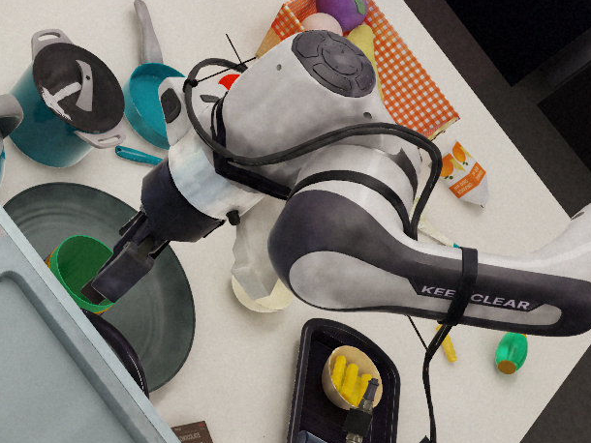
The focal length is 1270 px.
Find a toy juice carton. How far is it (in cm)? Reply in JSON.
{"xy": [475, 186], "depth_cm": 183.6}
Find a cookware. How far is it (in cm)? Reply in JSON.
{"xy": [69, 99], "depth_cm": 134.7}
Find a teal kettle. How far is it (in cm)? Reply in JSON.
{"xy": [1, 104], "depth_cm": 123.6}
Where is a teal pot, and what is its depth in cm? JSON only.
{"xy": [42, 137], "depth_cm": 136.4}
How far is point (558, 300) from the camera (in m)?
0.960
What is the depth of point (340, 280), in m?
0.959
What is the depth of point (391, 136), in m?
1.009
